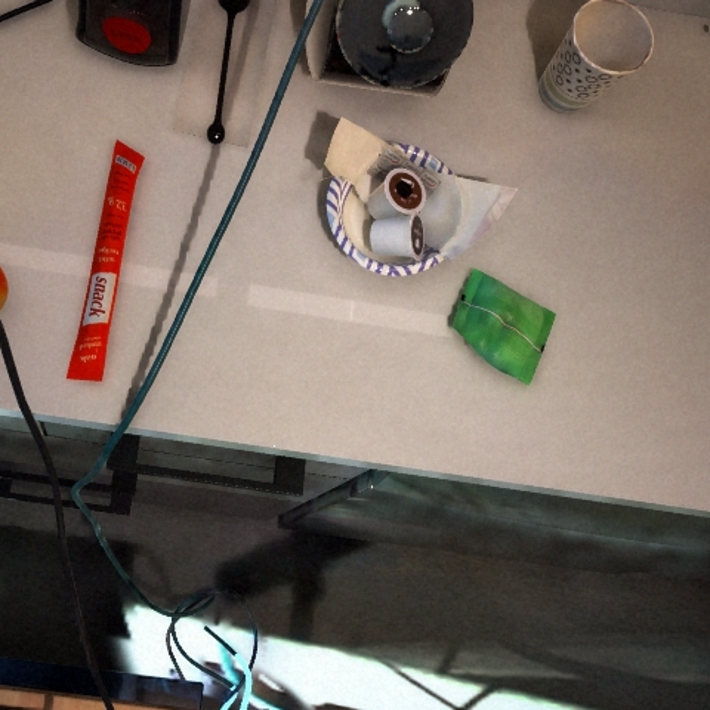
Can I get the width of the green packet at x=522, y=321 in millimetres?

104 mm.

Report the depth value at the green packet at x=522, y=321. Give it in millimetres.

1012 mm.

